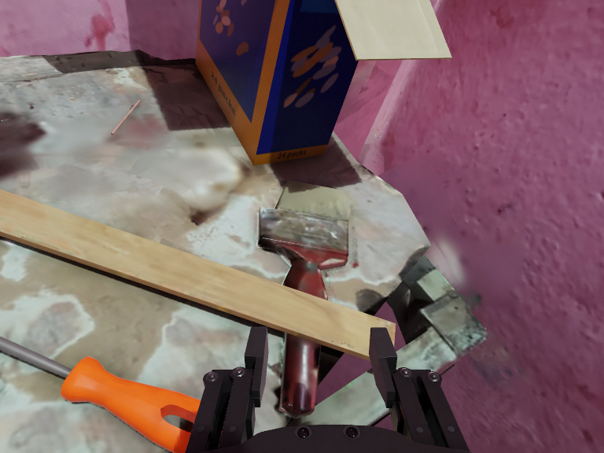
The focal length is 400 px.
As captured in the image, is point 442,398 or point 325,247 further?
point 325,247

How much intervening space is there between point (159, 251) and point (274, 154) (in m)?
0.184

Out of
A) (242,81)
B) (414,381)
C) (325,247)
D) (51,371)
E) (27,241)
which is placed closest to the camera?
(414,381)

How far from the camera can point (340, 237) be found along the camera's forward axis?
1.281 feet

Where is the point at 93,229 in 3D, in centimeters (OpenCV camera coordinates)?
(-16.9, 0.2, 32.3)

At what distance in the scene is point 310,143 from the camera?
468 mm

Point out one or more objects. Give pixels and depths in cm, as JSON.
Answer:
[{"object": "red handled paint brush", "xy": [312, 244], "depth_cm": 37.4}, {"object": "long wooden batten", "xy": [177, 265], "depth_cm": 31.8}]

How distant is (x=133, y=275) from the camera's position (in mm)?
303

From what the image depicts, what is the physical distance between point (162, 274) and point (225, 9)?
11.92 inches

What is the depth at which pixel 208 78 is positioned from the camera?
522 mm

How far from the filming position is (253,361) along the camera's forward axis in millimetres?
162

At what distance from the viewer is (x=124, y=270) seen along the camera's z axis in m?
0.304

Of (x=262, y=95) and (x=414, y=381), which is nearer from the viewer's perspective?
(x=414, y=381)

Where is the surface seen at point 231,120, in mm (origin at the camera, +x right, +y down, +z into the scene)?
(-85, -128, 480)

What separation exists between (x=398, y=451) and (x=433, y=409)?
0.088 feet

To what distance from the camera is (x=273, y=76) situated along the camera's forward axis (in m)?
0.369

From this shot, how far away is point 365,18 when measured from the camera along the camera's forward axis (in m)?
0.280

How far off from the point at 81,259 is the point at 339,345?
0.207 metres
